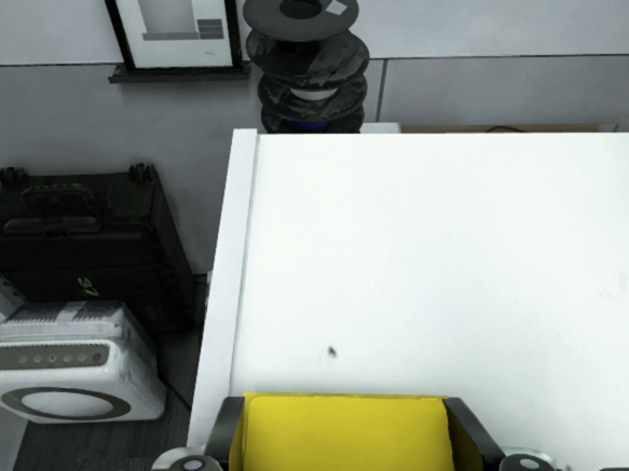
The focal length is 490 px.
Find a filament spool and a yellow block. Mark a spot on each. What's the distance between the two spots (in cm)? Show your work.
Filament spool: at (316, 101), depth ≈ 89.9 cm
Yellow block: at (377, 463), depth ≈ 13.6 cm
Offset across the image ≈ 34.7 cm
Depth offset = 89.9 - 13.6 = 76.3 cm
Total distance = √(offset across the image² + depth offset²) = √(34.7² + 76.3²) = 83.8 cm
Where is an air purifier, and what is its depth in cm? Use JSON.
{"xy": [33, 358], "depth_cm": 118.9}
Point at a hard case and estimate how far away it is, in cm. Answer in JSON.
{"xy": [90, 233], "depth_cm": 127.1}
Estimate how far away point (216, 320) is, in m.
0.193
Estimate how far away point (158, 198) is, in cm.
140.6
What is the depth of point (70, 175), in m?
1.404
